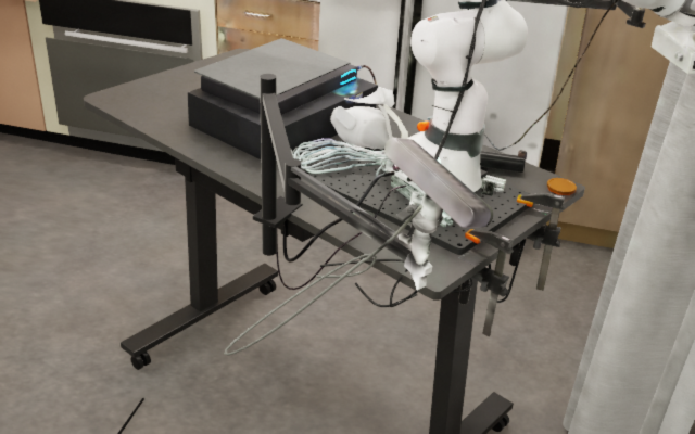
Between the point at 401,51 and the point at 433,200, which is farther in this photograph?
the point at 401,51

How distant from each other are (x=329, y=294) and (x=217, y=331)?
43.1 cm

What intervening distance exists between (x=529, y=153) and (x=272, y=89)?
1604 mm

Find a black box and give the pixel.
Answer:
[219,117]

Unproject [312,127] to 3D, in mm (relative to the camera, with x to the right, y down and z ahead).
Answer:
(-87, -220, 2068)

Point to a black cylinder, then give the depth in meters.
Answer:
(500,163), 2.036 meters

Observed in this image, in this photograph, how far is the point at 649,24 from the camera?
2820 millimetres

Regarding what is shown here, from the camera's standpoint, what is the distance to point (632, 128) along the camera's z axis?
301.5cm

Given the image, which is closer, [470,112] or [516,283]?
[470,112]

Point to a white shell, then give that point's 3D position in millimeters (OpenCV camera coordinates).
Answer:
(363, 120), at (38, -234, 2048)

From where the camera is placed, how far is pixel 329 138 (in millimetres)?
2096

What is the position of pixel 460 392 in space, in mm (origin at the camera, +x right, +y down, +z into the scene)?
(290, 448, 2147)

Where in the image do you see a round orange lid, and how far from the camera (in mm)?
[565,183], 1996 mm

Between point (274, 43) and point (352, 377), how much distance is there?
1.057 meters

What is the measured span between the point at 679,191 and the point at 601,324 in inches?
26.24

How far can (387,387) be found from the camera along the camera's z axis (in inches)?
102.52

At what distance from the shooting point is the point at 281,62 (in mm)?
2194

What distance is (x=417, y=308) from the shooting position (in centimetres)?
295.0

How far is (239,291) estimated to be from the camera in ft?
9.375

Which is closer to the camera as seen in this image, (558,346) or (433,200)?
(433,200)

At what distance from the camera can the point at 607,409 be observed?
1955mm
